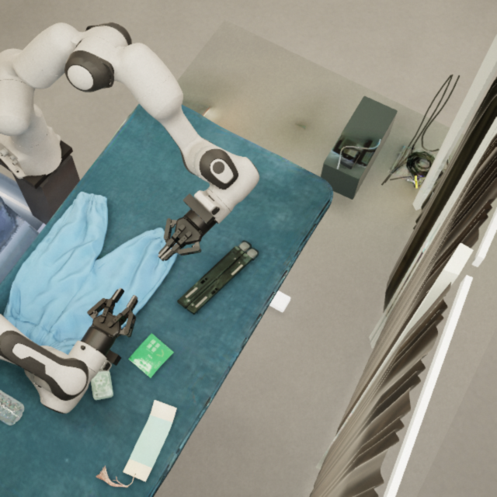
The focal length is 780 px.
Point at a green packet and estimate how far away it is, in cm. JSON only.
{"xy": [154, 348], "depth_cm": 216.7}
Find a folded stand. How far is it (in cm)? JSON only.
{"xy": [241, 252], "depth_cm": 229.1}
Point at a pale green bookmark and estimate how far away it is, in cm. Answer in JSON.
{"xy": [160, 415], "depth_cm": 209.3}
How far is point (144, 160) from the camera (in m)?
2.433
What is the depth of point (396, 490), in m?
1.005
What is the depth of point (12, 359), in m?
1.723
